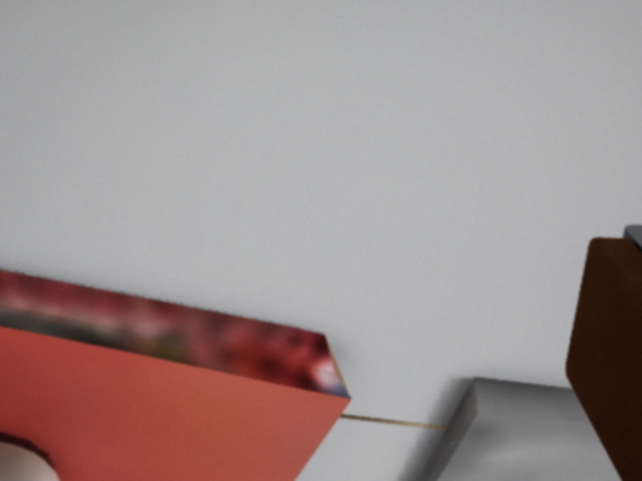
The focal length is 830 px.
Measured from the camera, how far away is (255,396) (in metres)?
0.21

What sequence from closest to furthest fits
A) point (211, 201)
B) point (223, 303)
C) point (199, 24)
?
point (199, 24) → point (211, 201) → point (223, 303)

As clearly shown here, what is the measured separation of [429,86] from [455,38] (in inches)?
0.44

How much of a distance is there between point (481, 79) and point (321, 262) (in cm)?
6.1

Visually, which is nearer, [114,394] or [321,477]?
[114,394]

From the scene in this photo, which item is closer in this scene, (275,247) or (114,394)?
(275,247)

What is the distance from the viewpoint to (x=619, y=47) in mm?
146

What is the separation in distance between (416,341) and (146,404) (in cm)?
7.2

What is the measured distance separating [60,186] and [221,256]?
0.04 metres

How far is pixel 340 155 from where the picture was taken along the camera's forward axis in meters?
0.17

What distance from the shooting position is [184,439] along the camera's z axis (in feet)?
0.76

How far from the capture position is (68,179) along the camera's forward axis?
0.574 ft

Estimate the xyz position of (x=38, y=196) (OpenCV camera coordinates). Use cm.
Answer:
(-6.1, -1.0, 18.0)

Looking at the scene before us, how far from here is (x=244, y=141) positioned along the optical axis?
0.542ft

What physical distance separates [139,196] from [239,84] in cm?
3.9

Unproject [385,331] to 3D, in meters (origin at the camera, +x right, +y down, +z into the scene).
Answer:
(0.017, 0.023, 0.214)

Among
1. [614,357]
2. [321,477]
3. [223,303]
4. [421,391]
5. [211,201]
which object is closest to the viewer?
[614,357]

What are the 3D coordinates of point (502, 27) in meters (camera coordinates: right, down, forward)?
(0.031, -0.037, 0.143)

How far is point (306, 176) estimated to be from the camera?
172 mm

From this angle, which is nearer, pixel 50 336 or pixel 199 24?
pixel 199 24

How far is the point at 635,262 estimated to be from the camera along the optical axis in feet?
0.22

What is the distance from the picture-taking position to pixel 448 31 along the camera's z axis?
14.4cm

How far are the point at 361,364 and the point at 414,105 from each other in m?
0.09
